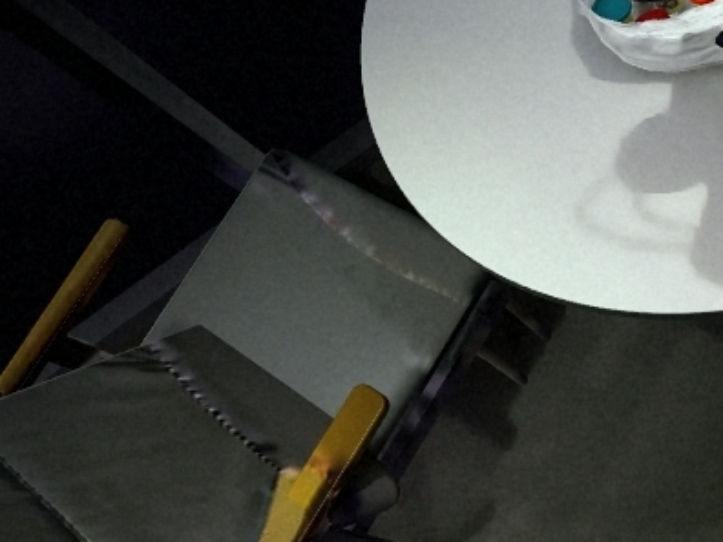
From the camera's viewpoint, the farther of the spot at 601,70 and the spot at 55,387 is the spot at 55,387.
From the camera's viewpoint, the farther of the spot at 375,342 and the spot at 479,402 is the spot at 479,402.
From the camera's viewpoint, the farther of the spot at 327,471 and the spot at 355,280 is the spot at 355,280.
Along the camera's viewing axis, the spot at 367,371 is 5.5 ft out.
